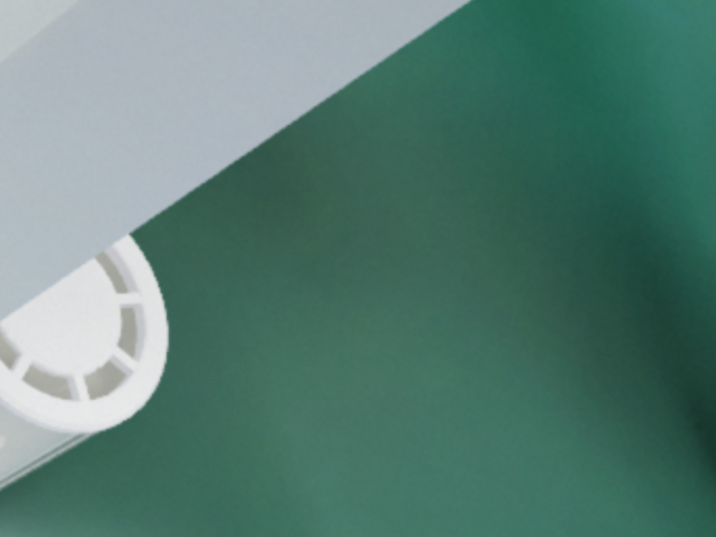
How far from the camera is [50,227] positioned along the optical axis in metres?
0.459

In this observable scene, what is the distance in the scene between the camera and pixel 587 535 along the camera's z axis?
85.1 centimetres

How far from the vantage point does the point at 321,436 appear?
80.6cm

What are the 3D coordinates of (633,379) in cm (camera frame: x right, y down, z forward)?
(7.4, 3.0, 88.4)

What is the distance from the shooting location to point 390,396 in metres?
0.826

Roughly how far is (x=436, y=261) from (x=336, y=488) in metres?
0.080

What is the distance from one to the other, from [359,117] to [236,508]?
12.7cm

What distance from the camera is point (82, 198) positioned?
452 millimetres

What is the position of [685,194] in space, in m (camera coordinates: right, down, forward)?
(0.092, -0.021, 0.928)

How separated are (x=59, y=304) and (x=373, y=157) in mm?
180

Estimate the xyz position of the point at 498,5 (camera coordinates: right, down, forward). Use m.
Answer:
(0.039, -0.073, 0.909)

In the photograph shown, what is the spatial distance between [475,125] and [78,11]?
0.472 m

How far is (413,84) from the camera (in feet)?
2.871

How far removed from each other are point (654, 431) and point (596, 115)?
94mm

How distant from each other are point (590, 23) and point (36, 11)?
519 mm

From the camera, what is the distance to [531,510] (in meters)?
0.841

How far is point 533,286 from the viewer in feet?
2.868

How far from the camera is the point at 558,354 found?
0.870 meters
